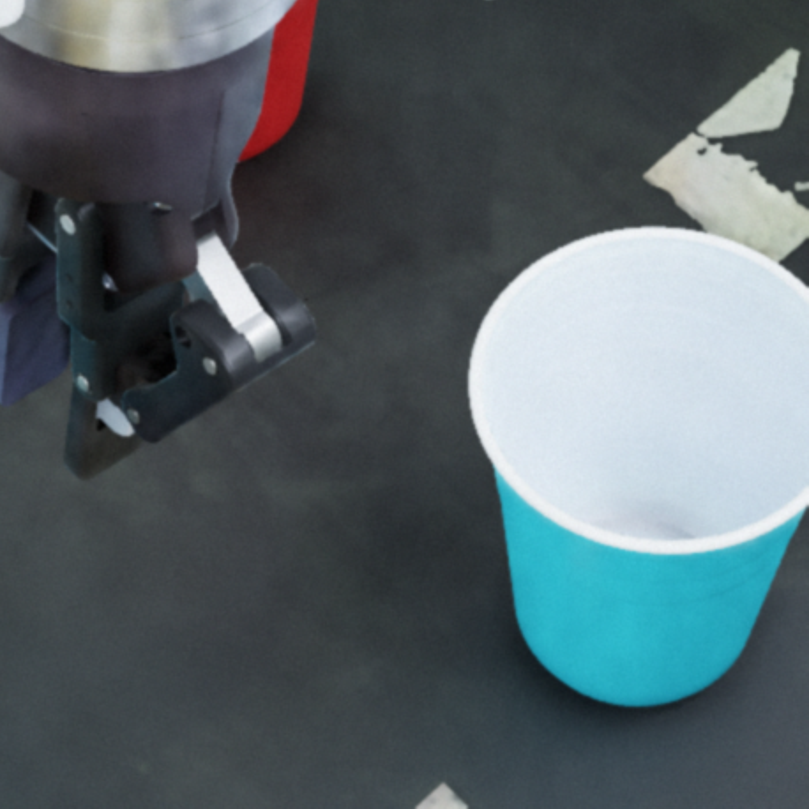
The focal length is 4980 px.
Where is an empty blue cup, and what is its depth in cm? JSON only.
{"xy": [643, 523], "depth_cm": 136.4}
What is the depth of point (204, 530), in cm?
136.8
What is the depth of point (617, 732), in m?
1.33
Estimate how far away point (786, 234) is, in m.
1.42
